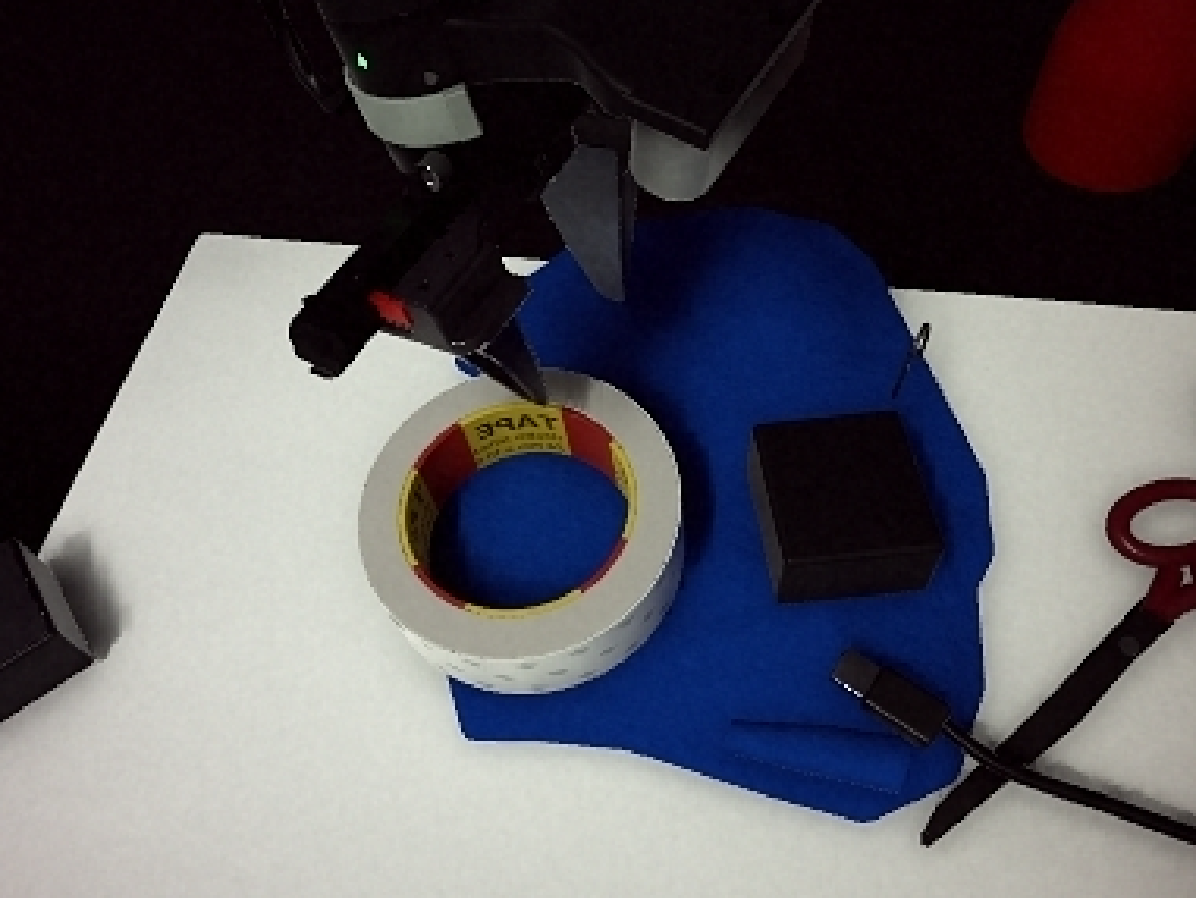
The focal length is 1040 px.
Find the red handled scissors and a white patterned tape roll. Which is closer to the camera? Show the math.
Red handled scissors: pixel (1115, 657), depth ≈ 34.6 cm
White patterned tape roll: pixel (434, 456), depth ≈ 38.4 cm
Comparison: 34.6 < 38.4
Closer to the camera: red handled scissors
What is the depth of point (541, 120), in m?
0.275
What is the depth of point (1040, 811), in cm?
32.8
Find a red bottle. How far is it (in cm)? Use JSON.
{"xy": [1163, 45], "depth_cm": 126.5}
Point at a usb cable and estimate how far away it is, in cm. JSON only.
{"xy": [867, 686], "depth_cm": 33.0}
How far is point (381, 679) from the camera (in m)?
0.376
